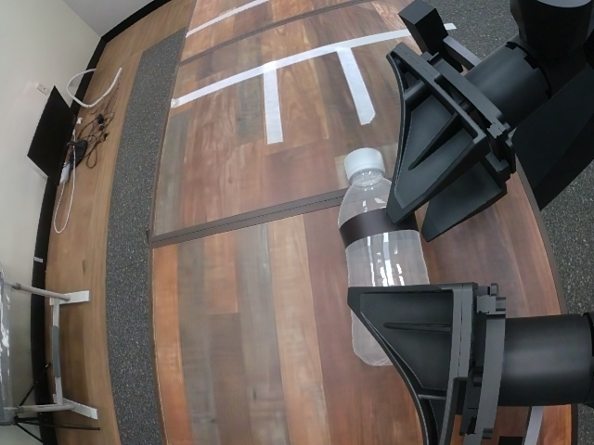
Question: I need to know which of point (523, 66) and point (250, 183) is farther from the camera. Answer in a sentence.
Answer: Of point (523, 66) and point (250, 183), the one farther from the camera is point (250, 183).

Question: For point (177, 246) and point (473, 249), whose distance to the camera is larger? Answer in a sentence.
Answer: Measured from the camera, the farther of point (177, 246) and point (473, 249) is point (177, 246).

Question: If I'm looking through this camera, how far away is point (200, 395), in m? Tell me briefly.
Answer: Measured from the camera, point (200, 395) is 0.372 meters away.

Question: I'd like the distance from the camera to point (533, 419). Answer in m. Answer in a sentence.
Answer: The estimated depth of point (533, 419) from the camera is 0.113 meters.

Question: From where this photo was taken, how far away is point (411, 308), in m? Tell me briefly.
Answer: The scene depth at point (411, 308) is 0.163 meters.

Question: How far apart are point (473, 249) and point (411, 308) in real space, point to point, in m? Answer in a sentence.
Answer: Measured in 3D, the distance from point (473, 249) to point (411, 308) is 0.222 meters.

